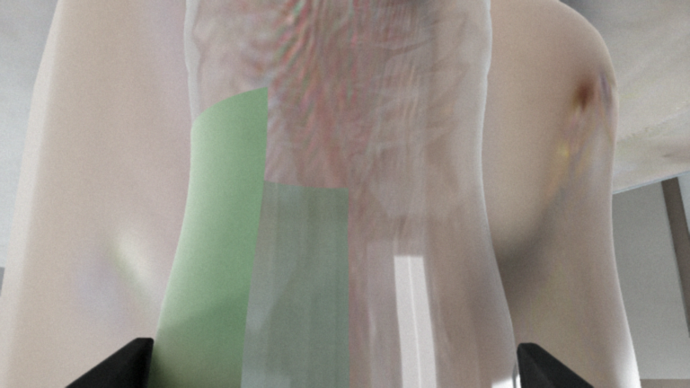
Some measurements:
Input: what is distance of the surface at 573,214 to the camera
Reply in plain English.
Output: Looking through the camera, the surface at 573,214 is about 10.1 inches away.
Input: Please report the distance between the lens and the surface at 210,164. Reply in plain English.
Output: The estimated depth of the surface at 210,164 from the camera is 4.2 inches.
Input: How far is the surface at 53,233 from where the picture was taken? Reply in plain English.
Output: The camera is separated from the surface at 53,233 by 8.2 inches.
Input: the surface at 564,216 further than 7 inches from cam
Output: yes
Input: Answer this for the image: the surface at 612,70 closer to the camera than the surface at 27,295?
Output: no
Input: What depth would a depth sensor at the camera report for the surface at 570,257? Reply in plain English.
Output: The camera's distance to the surface at 570,257 comes out to 9.8 inches.
